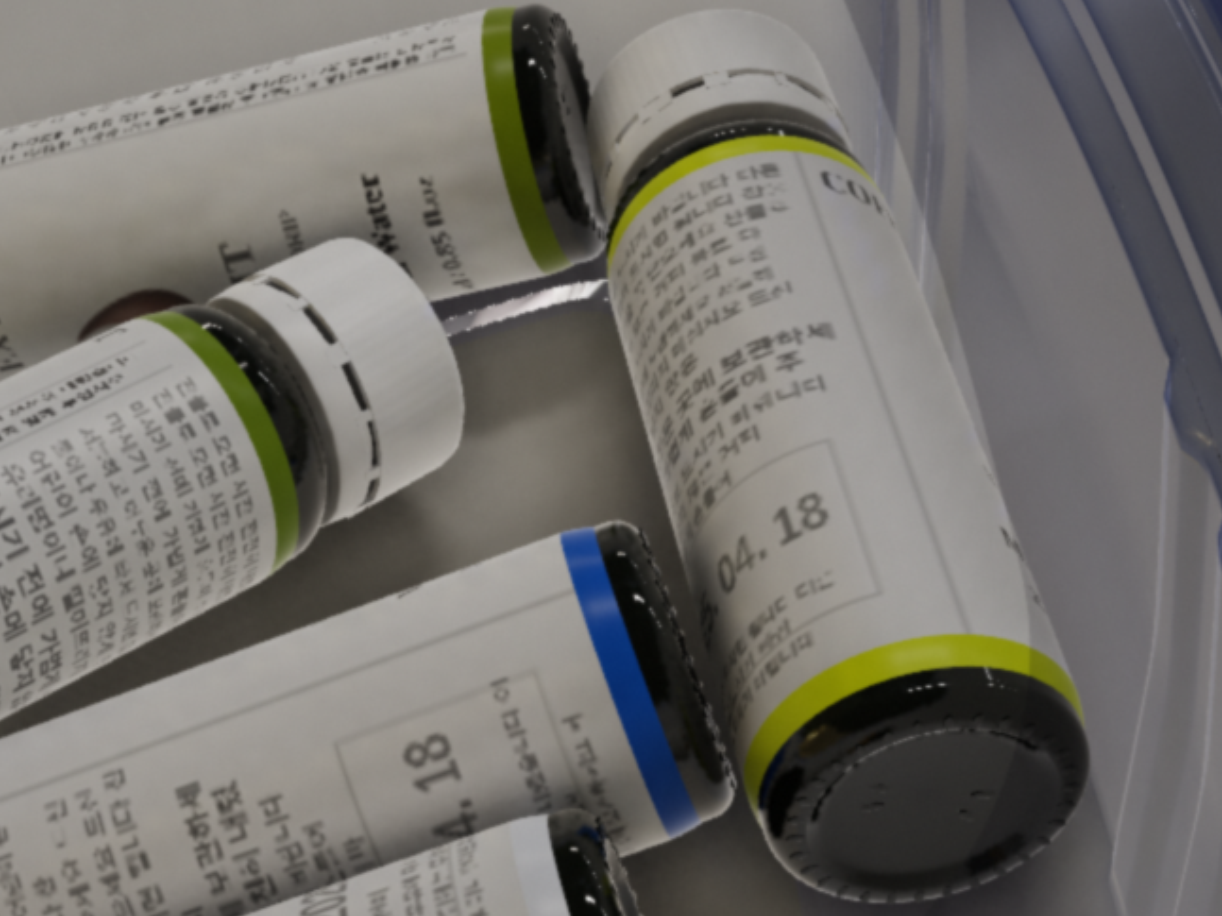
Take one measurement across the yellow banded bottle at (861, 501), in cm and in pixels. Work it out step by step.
Physical size ≈ 2.3 cm
Opposite edges: (680, 551), (989, 466)
Size in the image = √((989 − 680)² + (551 − 466)²) = 320 px
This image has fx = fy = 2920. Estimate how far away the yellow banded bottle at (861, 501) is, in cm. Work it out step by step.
Distance = focal length × physical size ÷ size in the image = 2920 × 2.3 ÷ 320 = 21.0 cm
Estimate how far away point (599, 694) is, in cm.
20.2
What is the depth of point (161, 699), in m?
0.211
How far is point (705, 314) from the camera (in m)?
0.220
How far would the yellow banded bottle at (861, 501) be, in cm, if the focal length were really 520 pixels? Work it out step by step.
Distance = focal length × physical size ÷ size in the image = 520 × 2.3 ÷ 320 = 3.7 cm
